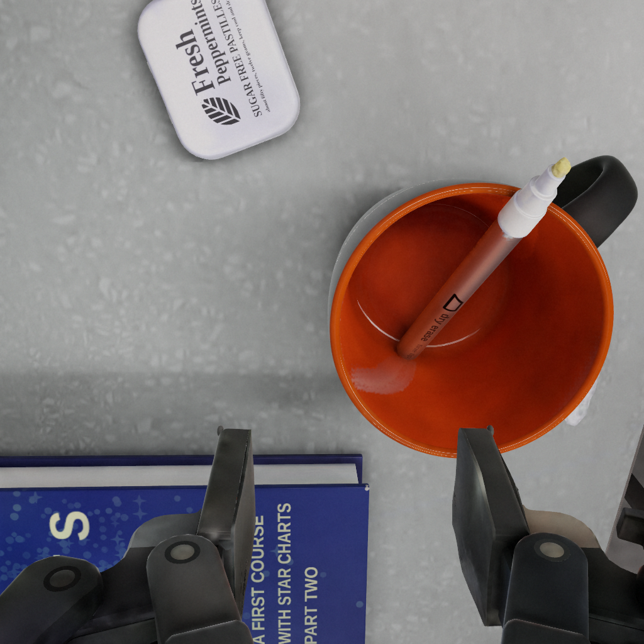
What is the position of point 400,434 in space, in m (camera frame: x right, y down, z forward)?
(0.025, 0.036, 0.238)

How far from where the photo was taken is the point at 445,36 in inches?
11.34

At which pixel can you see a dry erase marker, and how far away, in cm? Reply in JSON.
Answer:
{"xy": [510, 234], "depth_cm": 21.8}

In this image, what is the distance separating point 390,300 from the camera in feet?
1.000

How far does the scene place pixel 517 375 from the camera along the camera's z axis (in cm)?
27.2

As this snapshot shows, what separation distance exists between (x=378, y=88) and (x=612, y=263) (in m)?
0.123

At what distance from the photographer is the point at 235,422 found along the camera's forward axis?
12.87 inches

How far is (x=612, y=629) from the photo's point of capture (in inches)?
4.67

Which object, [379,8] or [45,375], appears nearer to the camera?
[379,8]

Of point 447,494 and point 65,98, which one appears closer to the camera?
point 65,98

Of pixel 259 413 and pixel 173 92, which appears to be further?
pixel 259 413

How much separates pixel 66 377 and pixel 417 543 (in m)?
0.175

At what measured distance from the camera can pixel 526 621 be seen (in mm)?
109

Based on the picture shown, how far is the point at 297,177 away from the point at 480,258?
3.83 inches

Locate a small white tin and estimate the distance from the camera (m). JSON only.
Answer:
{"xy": [241, 75], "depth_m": 0.275}

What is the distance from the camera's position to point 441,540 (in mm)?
346

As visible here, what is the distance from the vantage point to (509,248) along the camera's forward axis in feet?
0.739

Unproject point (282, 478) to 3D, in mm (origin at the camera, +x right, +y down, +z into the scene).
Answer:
(-17, 66, 315)

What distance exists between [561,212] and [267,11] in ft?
0.432
